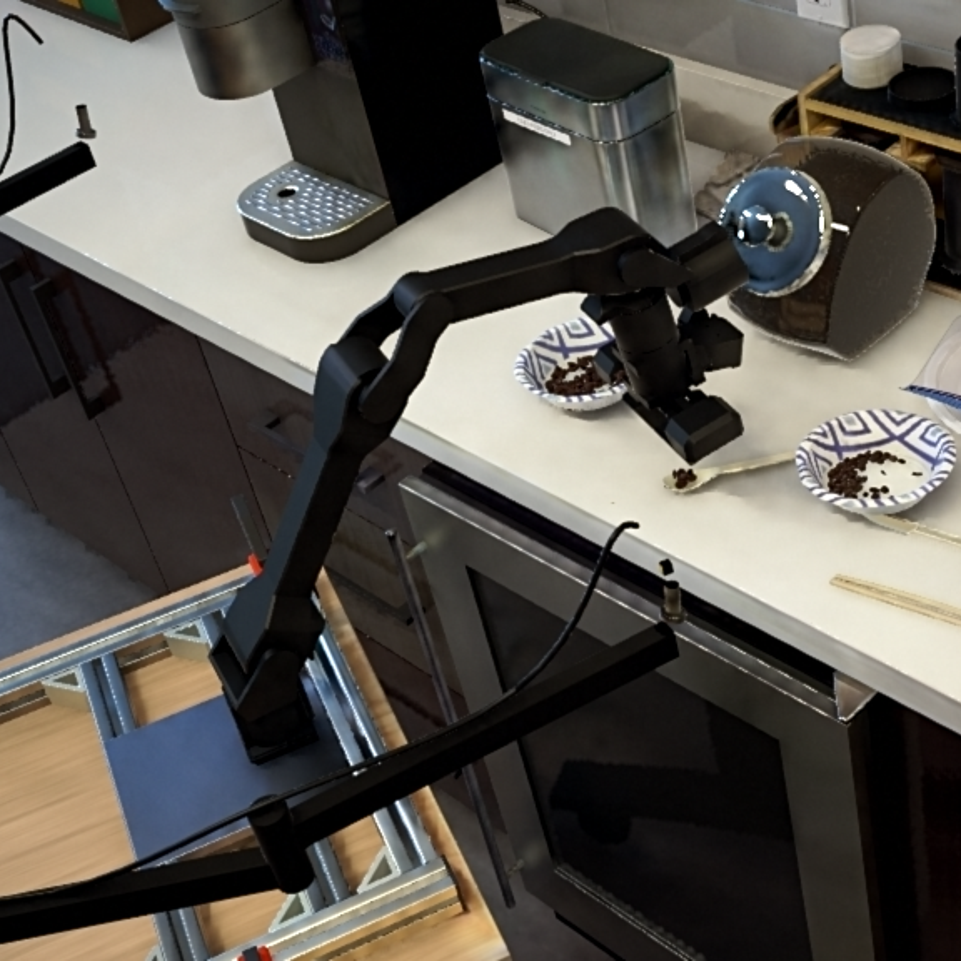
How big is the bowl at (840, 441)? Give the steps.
True span: about 14.9 cm
Edges: (795, 462), (954, 462)
Span in pixels = 954 - 795 = 159 px
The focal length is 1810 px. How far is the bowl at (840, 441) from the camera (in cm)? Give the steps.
Distance from the camera = focal length * true span / span in pixels = 1810 * 14.9 / 159 = 169.6 cm
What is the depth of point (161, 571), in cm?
285.6
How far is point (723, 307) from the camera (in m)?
2.000
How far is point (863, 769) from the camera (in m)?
1.624
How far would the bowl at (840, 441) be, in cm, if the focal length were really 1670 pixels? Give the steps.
Distance from the camera = focal length * true span / span in pixels = 1670 * 14.9 / 159 = 156.5 cm
